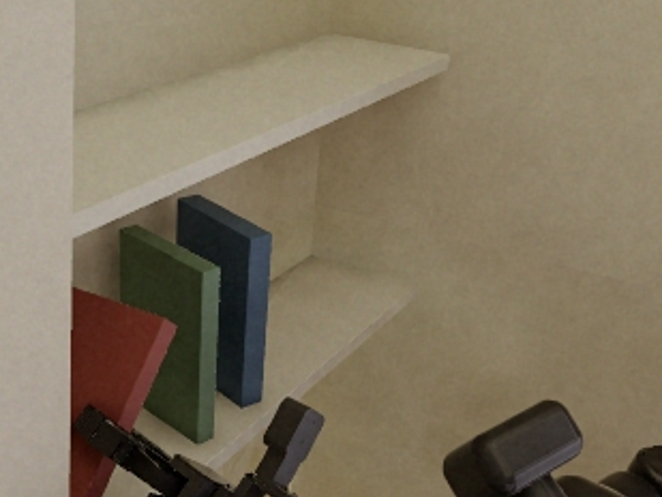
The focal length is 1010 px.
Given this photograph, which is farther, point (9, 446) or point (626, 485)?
point (626, 485)

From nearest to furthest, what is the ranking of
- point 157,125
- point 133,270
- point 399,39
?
point 157,125, point 133,270, point 399,39

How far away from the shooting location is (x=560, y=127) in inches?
58.23

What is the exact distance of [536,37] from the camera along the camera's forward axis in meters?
1.455

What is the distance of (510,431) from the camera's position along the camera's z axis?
1.140 m

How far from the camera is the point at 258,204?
1.521 meters

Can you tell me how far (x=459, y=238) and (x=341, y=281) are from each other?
0.202m

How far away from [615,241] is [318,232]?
492 millimetres

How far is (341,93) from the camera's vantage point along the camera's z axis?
4.126 feet

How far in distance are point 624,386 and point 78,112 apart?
93.4 cm

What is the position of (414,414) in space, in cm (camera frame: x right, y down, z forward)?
(14.5, 28.9, 174.3)

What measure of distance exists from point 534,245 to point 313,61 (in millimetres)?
443

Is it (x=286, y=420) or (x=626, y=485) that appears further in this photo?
(x=626, y=485)

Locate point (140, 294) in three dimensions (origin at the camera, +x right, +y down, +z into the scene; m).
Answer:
(-0.225, 0.054, 1.186)

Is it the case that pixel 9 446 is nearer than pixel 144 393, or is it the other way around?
pixel 9 446

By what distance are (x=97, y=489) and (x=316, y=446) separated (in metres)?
0.944

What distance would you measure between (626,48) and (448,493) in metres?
0.815

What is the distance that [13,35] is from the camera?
65.1 centimetres

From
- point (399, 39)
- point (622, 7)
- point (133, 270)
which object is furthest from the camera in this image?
point (399, 39)

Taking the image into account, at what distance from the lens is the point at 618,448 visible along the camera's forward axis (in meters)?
1.596

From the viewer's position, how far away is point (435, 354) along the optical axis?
1.687 metres

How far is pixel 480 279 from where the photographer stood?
160.8cm

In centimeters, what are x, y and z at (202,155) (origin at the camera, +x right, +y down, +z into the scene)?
(-12.6, -9.1, 99.3)
